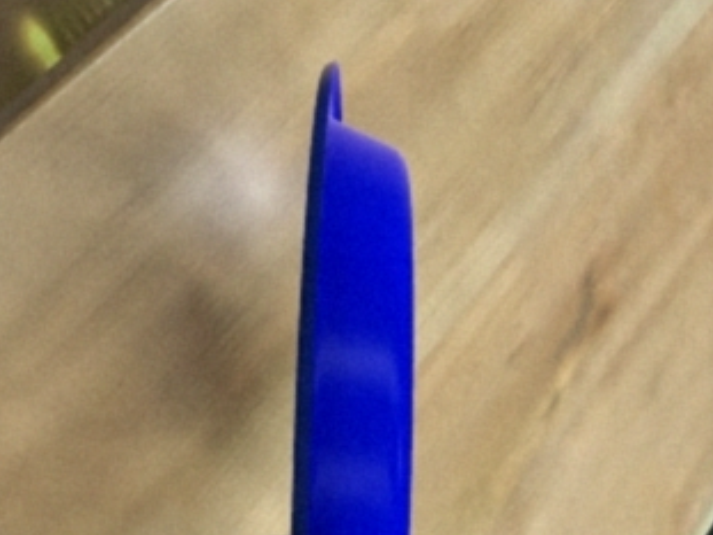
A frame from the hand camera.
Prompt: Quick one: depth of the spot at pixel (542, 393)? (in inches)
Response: 22.5 inches

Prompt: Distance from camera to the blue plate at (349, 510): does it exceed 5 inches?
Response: yes

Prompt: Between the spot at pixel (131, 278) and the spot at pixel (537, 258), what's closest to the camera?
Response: the spot at pixel (131, 278)

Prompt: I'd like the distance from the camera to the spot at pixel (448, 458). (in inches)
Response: 20.5 inches

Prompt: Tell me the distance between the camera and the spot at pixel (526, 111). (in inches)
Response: 20.8 inches

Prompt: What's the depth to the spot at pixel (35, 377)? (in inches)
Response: 13.7 inches

